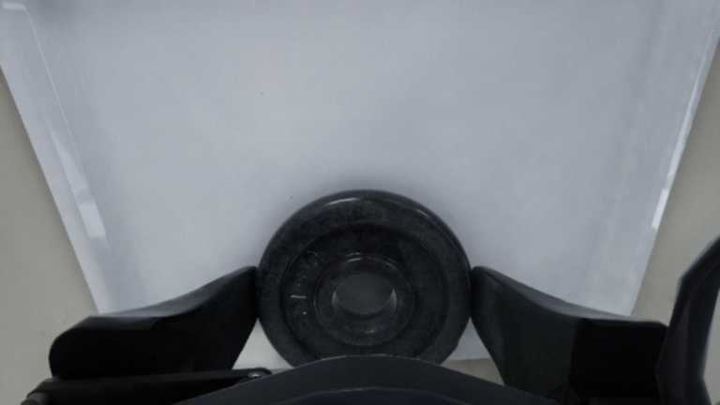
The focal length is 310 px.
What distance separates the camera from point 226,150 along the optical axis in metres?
0.14

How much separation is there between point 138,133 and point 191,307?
8.5 centimetres

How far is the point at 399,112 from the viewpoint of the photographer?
0.13m

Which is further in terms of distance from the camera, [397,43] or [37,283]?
[37,283]

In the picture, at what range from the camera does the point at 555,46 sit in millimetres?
124

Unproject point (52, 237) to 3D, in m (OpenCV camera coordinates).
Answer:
(-0.150, 0.017, 0.152)

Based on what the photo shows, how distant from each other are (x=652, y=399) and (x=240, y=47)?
0.16 meters

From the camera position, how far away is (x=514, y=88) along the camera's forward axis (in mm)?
129

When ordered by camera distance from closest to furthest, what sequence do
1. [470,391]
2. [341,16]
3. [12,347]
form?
1. [470,391]
2. [341,16]
3. [12,347]

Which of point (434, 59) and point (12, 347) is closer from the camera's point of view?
point (434, 59)

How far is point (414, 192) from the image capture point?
5.66 inches

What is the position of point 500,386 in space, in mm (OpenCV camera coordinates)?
(24, 32, 53)

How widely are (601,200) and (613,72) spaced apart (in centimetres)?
5.7

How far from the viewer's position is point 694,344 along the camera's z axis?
0.03 m

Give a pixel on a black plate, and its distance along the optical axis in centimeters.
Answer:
[427, 284], 13.1 centimeters

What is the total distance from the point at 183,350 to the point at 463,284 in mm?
100

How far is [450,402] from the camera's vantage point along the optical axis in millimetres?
46

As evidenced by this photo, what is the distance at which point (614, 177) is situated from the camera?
5.63 inches
